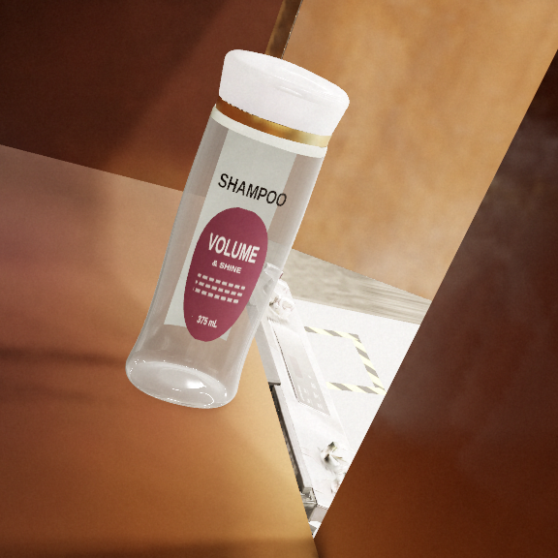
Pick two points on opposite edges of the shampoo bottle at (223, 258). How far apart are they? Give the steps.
Actual span ≈ 6.6 cm
Edges: (169, 239), (278, 278)
Span in the image = √((278 − 169)² + (278 − 239)²) = 116 px
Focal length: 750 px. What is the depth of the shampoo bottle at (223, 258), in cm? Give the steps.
Distance from the camera = focal length × actual span / span in the image = 750 × 6.6 / 116 = 42.7 cm
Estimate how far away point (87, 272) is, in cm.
55.7
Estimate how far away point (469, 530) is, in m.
0.292
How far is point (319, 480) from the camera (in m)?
1.164
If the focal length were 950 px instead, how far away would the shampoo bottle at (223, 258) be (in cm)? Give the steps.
Distance from the camera = focal length × actual span / span in the image = 950 × 6.6 / 116 = 54.1 cm
